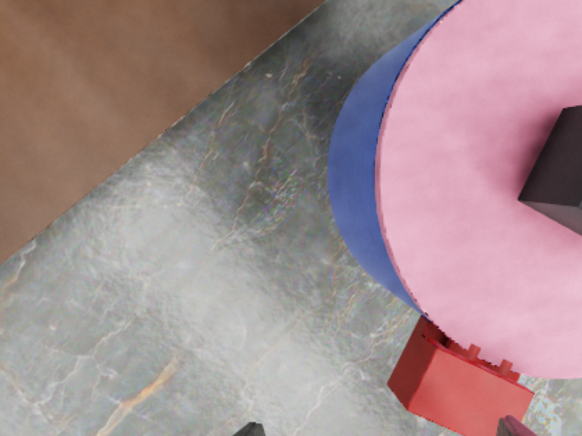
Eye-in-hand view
Operator: Please find the distance between pixel (349, 396) and the gripper's fingertips. Use centimetres. Just the number.
Robot: 19.3
Operator: does the gripper need to shift right to line up with pixel (217, 165)
Return a boolean.
Robot: false
Operator: For this image, determine the depth of pixel (217, 165). Use centimetres. Just the number.
Robot: 29.6
